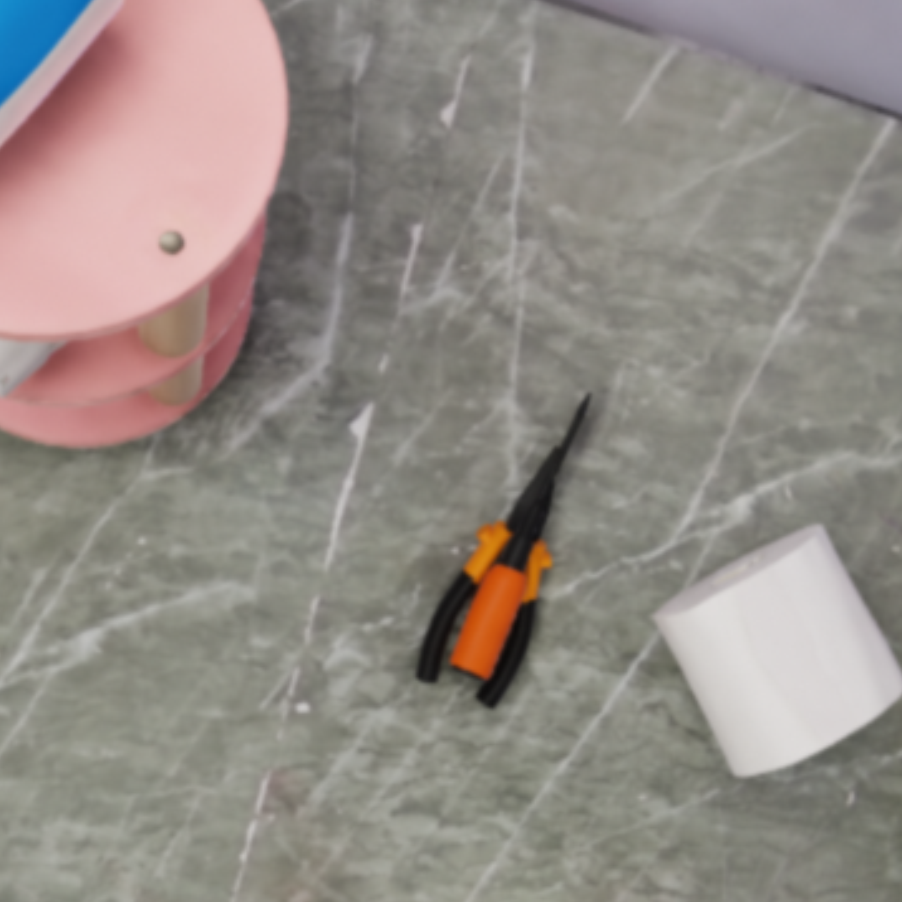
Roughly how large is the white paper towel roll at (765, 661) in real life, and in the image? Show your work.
Actual size ~ 10.7 cm
Edge pixels: (695, 698), (866, 609)
Size in pixels = sqrt((866 - 695)**2 + (698 - 609)**2) = 193 px
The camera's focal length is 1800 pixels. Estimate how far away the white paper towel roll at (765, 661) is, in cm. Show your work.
Distance from the camera = focal length * actual size / size in pixels = 1800 * 10.7 / 193 = 99.8 cm
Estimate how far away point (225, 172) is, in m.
0.672
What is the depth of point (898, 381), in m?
1.124
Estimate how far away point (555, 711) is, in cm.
103.5
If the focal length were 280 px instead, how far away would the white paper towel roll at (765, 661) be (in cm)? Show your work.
Distance from the camera = focal length * actual size / size in pixels = 280 * 10.7 / 193 = 15.5 cm
